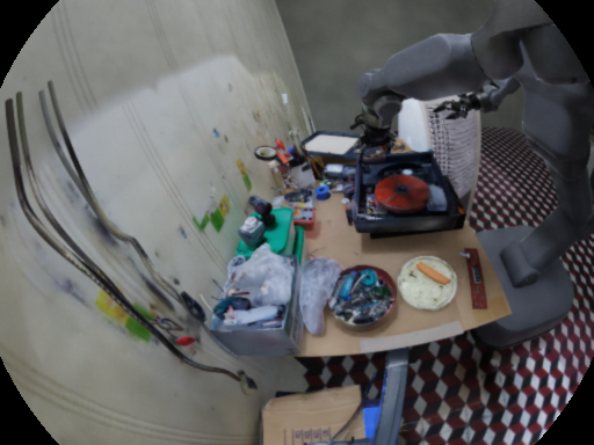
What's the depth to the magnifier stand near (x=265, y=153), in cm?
~69.1 cm
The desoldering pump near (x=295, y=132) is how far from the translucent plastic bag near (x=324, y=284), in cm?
~58.6 cm
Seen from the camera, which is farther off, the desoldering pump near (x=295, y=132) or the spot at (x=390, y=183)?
the desoldering pump near (x=295, y=132)
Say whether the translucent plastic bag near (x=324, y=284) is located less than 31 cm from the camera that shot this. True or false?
false
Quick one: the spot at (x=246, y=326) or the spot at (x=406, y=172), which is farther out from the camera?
the spot at (x=406, y=172)
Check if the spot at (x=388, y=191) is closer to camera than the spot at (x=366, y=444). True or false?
false
